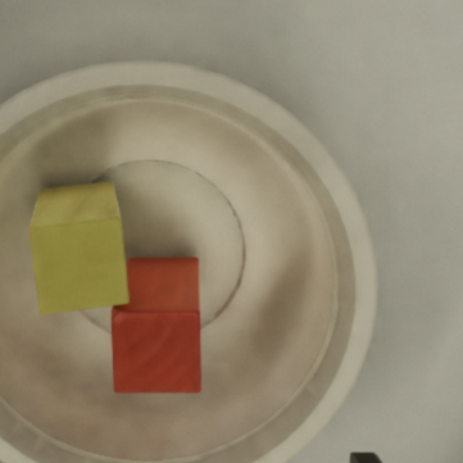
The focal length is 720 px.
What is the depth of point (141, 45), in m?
0.282
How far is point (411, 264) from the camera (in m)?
0.301
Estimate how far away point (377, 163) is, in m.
0.292
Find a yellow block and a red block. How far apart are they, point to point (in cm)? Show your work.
Yellow block: pixel (84, 239), depth ≈ 22.6 cm
Red block: pixel (171, 311), depth ≈ 23.3 cm
Difference across the image ≈ 3.6 cm
Depth difference = 23.3 - 22.6 = 0.7 cm
Straight-line distance = √(difference across the image² + depth difference²) = √(3.6² + 0.7²) = 3.7 cm
